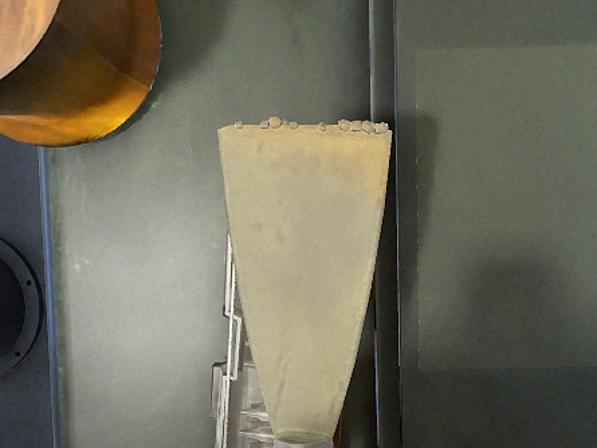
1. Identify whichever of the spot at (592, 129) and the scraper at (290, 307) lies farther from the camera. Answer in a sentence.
Between the spot at (592, 129) and the scraper at (290, 307), the greater distance from the camera belongs to the spot at (592, 129).
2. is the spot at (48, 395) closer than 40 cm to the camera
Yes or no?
No.
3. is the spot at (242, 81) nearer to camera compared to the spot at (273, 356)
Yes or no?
No.
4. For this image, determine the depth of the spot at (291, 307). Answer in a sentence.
The spot at (291, 307) lies at roughly 17.2 cm from the camera.
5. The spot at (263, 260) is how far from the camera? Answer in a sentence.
From where the picture was taken, the spot at (263, 260) is about 17.3 cm away.
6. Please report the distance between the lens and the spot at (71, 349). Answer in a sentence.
From the lens, the spot at (71, 349) is about 27.6 cm away.
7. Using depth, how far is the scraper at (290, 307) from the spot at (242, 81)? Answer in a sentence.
The scraper at (290, 307) and the spot at (242, 81) sit about 13.2 cm from each other.
